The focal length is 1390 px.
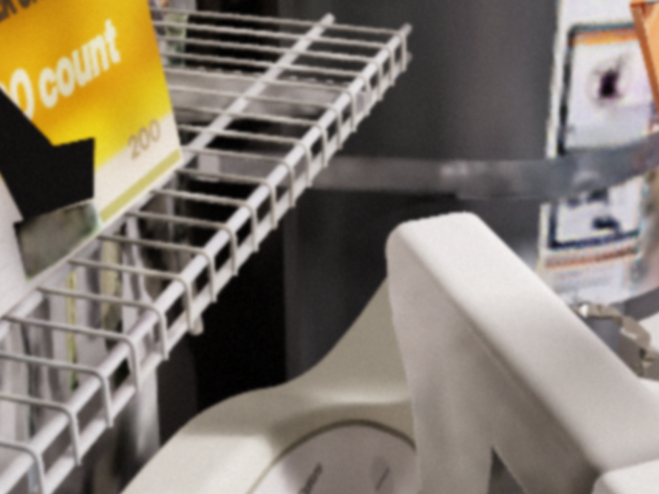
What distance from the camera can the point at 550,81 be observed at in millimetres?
1158

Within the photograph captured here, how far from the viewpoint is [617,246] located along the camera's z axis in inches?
49.16

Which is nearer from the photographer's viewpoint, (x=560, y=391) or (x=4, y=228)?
(x=560, y=391)

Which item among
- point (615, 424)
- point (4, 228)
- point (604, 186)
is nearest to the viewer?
point (615, 424)

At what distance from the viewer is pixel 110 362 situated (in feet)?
1.75

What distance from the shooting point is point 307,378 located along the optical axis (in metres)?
0.93

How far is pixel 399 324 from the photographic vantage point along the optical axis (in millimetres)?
204

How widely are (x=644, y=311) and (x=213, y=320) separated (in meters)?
0.52

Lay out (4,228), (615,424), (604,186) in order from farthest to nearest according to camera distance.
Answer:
(604,186)
(4,228)
(615,424)

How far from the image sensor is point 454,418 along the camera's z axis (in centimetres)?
18.3

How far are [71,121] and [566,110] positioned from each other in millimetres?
682

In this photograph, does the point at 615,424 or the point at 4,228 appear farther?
the point at 4,228

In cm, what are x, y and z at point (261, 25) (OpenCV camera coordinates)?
(-7.7, -25.3, 161.1)

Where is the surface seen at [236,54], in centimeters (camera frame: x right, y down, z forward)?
(-10.2, -21.2, 154.9)

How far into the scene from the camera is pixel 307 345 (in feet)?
4.65

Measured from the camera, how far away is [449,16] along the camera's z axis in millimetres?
1147

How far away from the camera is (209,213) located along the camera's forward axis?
1538mm

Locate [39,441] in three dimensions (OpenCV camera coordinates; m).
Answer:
(-0.100, 0.068, 0.487)

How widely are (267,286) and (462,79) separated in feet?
2.13

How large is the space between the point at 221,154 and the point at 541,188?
554mm

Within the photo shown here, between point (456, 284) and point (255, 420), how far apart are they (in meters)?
0.60

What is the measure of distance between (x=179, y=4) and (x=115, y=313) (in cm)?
25.3
